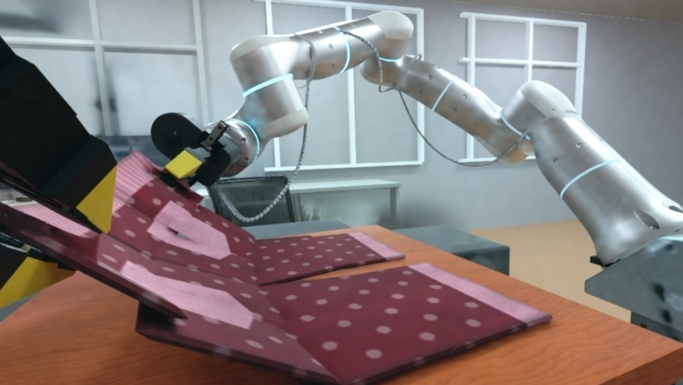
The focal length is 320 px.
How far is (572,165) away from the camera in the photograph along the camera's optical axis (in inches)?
24.72

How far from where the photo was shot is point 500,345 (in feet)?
0.602

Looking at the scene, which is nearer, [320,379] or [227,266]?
[320,379]

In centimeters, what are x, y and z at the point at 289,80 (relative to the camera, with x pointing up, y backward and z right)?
(20.7, -58.6, -9.6)

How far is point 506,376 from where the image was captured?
0.158m

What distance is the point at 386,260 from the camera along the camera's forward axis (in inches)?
13.01

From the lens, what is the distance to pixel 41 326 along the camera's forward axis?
0.220 metres

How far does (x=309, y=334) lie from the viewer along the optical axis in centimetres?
19.1

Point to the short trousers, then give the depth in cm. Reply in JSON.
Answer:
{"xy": [233, 289], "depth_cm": 23.1}

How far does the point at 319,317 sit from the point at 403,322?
55 millimetres

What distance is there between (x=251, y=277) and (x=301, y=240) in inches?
4.75

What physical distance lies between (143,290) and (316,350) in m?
0.101

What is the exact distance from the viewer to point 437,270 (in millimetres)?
290

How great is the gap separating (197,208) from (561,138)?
68.9cm

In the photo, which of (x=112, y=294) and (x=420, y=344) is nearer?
(x=420, y=344)

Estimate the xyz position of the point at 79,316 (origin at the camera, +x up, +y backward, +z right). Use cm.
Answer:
(-9.2, -23.3, -19.5)

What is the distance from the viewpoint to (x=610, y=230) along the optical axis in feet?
1.832

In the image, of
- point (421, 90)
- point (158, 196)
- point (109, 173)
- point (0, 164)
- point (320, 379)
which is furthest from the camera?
point (421, 90)
